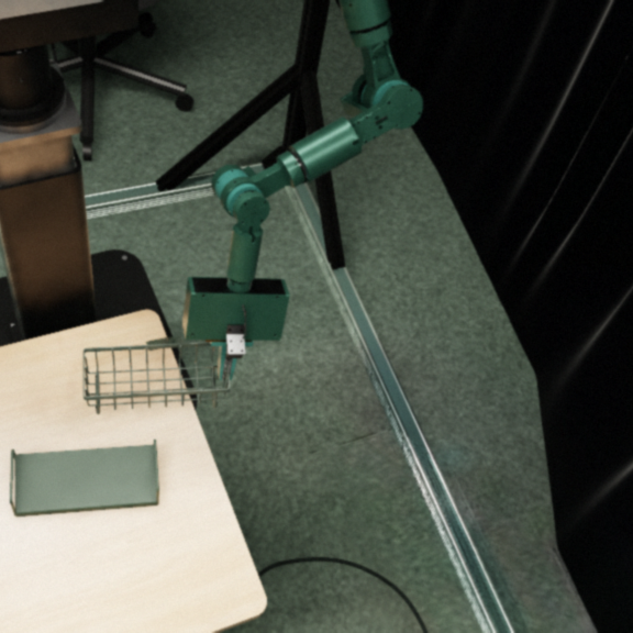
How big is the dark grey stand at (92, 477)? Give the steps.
Actual span ≈ 23.5 cm
Edges: (10, 483), (158, 473)
Apparent span = sqrt((158 - 10)^2 + (483 - 473)^2) = 148 px
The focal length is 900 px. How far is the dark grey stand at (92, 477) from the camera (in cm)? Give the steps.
Depth = focal length * actual span / apparent span = 900 * 23.5 / 148 = 142.9 cm
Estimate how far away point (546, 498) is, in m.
2.247
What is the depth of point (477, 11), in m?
2.453
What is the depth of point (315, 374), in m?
2.377
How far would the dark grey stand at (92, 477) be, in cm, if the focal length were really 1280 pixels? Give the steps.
Depth = focal length * actual span / apparent span = 1280 * 23.5 / 148 = 203.2 cm
